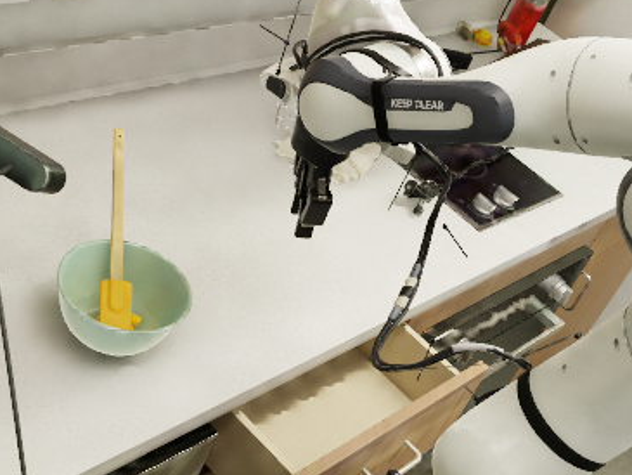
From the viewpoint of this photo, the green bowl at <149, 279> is 147 centimetres away.
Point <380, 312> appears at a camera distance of 168 centimetres.
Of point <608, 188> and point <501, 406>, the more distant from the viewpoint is point <608, 188>.
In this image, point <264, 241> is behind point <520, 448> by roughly 68 centimetres.
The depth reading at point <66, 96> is 181 centimetres.
